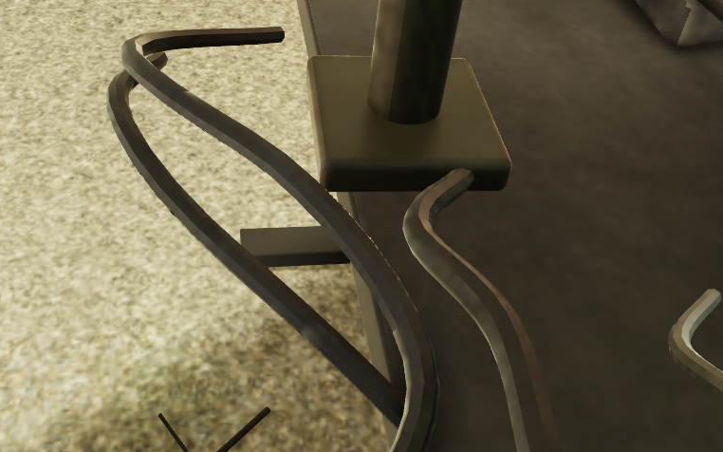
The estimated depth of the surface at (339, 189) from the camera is 8in.
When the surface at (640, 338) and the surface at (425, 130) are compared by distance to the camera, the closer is the surface at (640, 338).
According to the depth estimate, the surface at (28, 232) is 48in from the camera.
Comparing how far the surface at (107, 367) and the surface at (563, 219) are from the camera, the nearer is the surface at (563, 219).
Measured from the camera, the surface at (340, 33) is 11in away.
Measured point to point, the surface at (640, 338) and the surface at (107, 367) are 38in apart.
